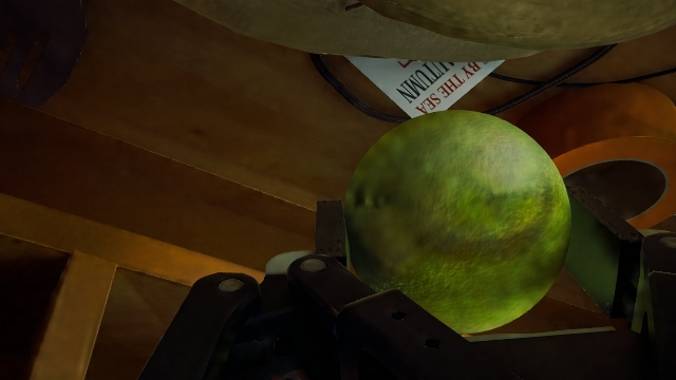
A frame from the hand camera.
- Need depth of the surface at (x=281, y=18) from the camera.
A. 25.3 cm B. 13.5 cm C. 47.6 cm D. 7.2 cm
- A.
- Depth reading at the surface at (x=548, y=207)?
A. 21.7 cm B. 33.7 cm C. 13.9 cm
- C.
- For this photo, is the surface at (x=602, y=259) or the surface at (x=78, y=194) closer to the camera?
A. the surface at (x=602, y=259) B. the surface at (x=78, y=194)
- A.
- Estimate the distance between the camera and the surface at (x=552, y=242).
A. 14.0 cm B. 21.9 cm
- A.
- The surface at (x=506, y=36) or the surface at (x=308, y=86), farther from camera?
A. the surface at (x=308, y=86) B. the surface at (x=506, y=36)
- A.
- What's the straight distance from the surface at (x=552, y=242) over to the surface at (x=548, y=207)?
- 0.9 cm
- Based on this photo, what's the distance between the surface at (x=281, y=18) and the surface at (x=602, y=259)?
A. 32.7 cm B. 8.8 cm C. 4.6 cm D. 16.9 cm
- D.
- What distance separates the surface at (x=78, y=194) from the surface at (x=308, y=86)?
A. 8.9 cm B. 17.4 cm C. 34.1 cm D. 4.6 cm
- B.
